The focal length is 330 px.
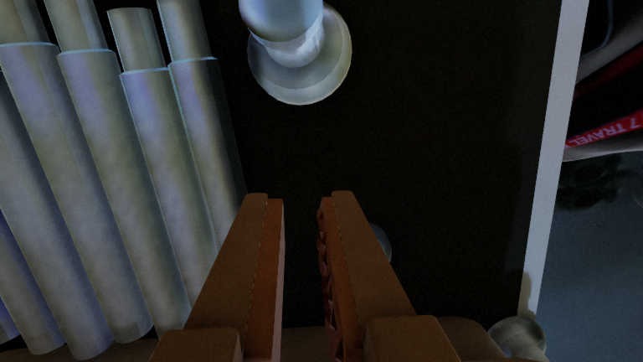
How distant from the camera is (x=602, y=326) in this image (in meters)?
1.223

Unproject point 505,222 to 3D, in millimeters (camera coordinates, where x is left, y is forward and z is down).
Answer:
(-91, 161, 20)

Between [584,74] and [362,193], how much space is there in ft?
2.091

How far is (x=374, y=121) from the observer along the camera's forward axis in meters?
0.139

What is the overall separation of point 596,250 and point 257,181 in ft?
4.509

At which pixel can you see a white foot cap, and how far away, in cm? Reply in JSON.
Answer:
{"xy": [291, 51], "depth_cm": 8.4}

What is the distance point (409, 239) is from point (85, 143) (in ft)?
0.476

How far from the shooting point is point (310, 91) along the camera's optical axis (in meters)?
0.100

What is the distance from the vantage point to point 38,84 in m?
0.110

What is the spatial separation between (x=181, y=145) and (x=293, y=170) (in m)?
0.047

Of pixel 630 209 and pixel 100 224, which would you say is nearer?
pixel 100 224

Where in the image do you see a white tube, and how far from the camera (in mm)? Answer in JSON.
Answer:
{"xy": [207, 93], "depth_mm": 115}

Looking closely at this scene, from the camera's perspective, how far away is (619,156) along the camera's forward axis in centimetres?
98.4

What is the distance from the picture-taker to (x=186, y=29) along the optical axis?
0.357ft

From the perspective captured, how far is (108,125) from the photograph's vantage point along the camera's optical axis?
0.116 m

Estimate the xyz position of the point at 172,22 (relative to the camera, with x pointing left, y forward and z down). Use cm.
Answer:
(4.9, 10.7, -5.2)

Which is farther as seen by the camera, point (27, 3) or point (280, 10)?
point (27, 3)

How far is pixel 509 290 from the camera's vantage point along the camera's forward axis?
176 millimetres

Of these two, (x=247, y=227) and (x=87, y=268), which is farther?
(x=87, y=268)
